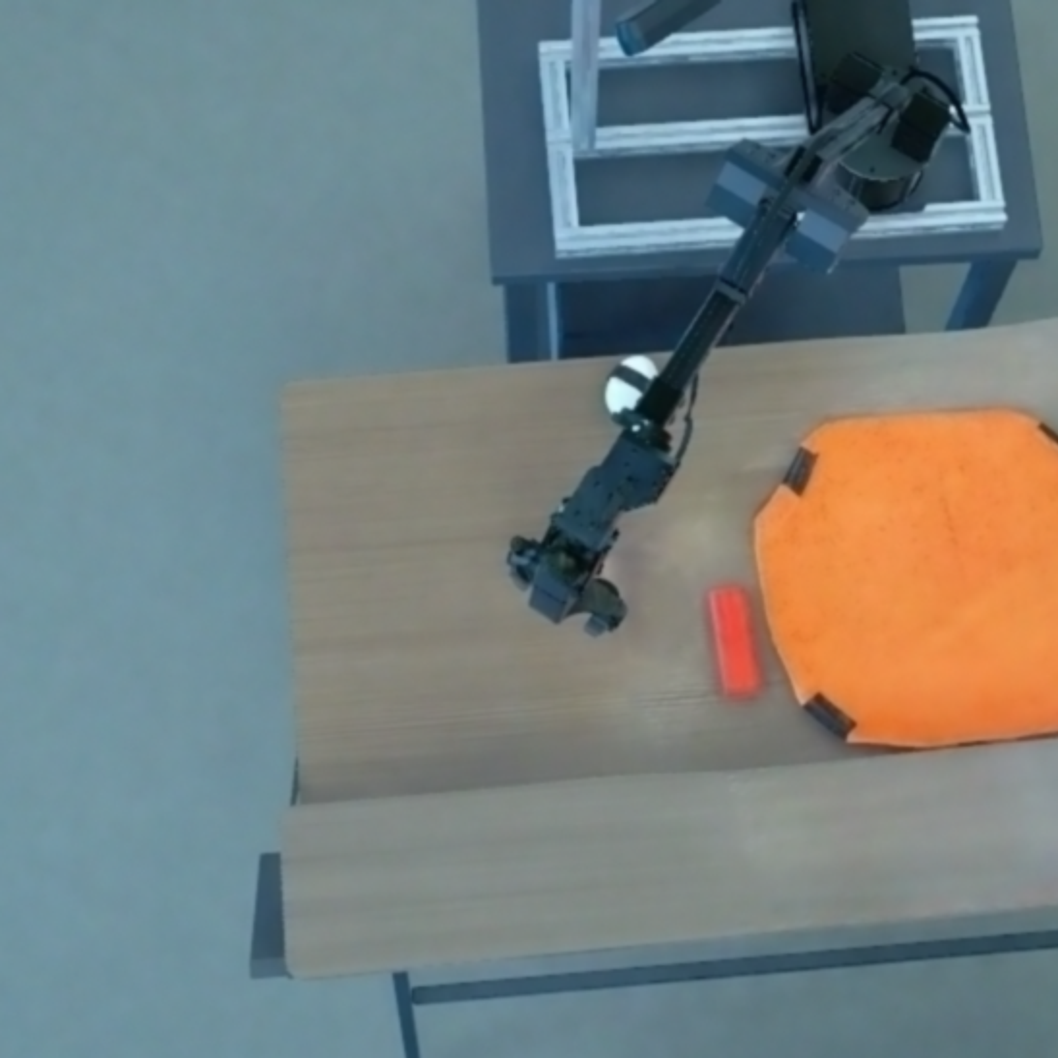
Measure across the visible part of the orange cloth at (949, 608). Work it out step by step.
Physical size ≈ 27.9 cm
Edge pixels: (929, 414), (963, 742)
Size in the image = sqrt((963 - 929)^2 + (742 - 414)^2) = 330 px
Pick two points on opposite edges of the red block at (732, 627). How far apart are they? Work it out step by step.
Physical size ≈ 8.9 cm
Edge pixels: (726, 588), (743, 696)
Size in the image = sqrt((743 - 726)^2 + (696 - 588)^2) = 109 px
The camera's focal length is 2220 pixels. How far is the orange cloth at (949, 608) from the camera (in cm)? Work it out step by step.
Distance from the camera = focal length * physical size / size in the image = 2220 * 27.9 / 330 = 187.7 cm
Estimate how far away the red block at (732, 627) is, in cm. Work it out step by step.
Distance from the camera = focal length * physical size / size in the image = 2220 * 8.9 / 109 = 181.3 cm
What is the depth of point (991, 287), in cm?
197.5
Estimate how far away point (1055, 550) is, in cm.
181.0
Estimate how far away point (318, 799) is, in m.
1.740
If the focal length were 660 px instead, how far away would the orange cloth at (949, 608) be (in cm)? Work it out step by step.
Distance from the camera = focal length * physical size / size in the image = 660 * 27.9 / 330 = 55.8 cm
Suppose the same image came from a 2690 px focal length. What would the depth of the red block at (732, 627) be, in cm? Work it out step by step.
Distance from the camera = focal length * physical size / size in the image = 2690 * 8.9 / 109 = 219.6 cm
